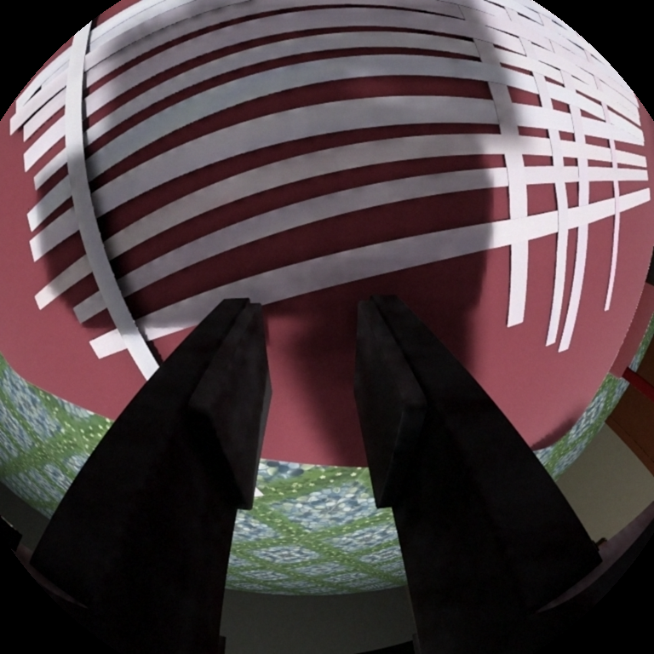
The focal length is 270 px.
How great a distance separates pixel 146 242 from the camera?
0.222 ft

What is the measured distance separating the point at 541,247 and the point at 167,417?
0.126 meters

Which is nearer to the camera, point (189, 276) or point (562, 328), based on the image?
point (189, 276)

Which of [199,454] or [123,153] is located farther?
[123,153]

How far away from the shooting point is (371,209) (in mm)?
72

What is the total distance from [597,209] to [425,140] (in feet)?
0.340

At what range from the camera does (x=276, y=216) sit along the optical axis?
0.227 ft

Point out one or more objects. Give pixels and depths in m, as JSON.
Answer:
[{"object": "white strip", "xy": [107, 289], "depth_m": 0.067}]

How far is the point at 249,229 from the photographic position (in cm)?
7.0

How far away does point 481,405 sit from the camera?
0.026 meters

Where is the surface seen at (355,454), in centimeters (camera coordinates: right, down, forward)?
(1.3, 6.0, 11.5)

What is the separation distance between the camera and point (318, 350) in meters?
0.089

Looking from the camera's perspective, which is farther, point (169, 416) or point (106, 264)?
point (106, 264)

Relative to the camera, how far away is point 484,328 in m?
0.093

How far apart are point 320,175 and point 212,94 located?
4.3 centimetres

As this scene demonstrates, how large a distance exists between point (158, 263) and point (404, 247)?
0.076 meters

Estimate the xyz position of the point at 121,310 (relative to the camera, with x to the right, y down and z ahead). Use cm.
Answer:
(-6.9, -0.6, 7.1)

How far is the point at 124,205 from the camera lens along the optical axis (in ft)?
0.202
